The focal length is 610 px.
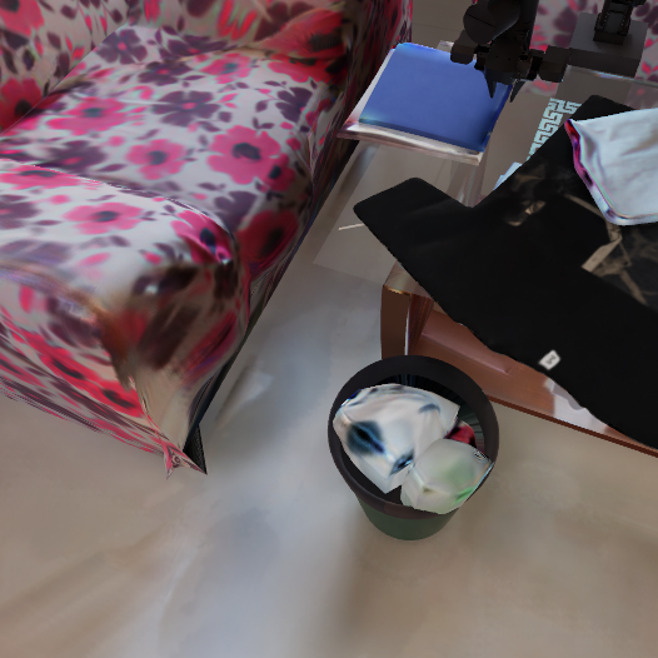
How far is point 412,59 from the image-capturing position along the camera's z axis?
1167 millimetres

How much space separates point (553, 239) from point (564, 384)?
0.829ft

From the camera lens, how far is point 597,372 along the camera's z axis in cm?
80.0

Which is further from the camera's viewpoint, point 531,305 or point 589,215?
point 589,215

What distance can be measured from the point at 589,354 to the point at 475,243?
0.239 m

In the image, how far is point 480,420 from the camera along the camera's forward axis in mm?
1023

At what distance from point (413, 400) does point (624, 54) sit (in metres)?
0.834

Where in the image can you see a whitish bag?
(438,468)

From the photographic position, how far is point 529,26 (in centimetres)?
92.7

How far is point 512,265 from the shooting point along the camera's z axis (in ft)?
2.970

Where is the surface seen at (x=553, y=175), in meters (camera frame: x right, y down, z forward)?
(0.376, -0.255, 1.006)

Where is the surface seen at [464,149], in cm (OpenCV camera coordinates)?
(23.5, -30.7, 103.9)

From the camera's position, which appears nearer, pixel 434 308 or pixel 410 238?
pixel 410 238

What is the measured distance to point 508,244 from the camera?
92.9 cm

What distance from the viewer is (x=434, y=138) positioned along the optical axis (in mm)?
1050

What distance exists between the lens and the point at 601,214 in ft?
3.123

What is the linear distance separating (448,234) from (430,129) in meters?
0.226

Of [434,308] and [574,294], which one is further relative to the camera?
[434,308]
